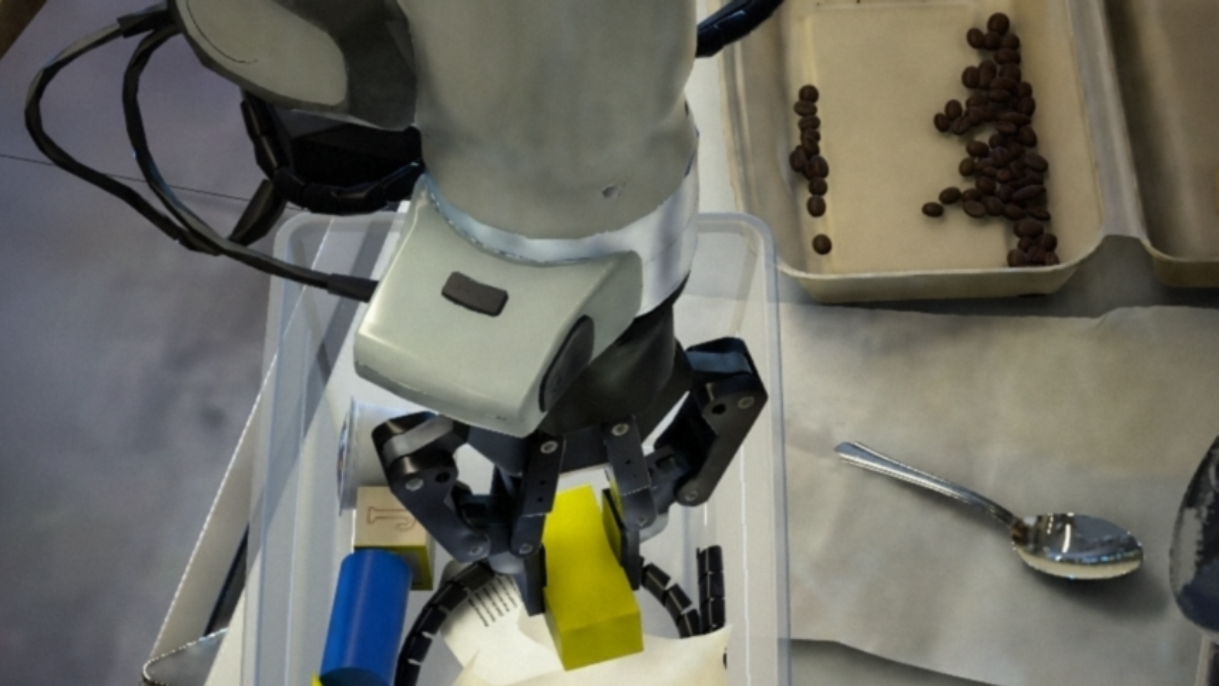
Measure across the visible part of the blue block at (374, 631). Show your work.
Actual size ≈ 2.9 cm
Edge pixels: (329, 623), (401, 636)
Size in the image = √((401 − 329)² + (636 − 623)²) = 73 px
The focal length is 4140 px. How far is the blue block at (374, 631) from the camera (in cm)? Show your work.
Depth = focal length × actual size ÷ size in the image = 4140 × 2.9 ÷ 73 = 164.5 cm
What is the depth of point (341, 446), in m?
1.668
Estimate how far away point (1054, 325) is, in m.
1.724
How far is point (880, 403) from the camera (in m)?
1.727
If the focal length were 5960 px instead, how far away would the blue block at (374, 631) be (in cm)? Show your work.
Depth = focal length × actual size ÷ size in the image = 5960 × 2.9 ÷ 73 = 236.8 cm
